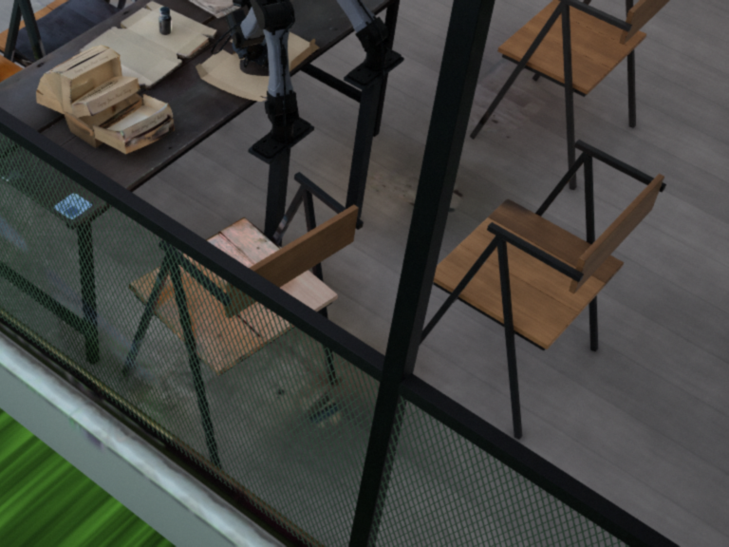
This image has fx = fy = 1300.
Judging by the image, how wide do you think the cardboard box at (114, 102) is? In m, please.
0.11 m
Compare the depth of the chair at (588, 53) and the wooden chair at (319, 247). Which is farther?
the chair
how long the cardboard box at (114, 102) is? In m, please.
0.21 m
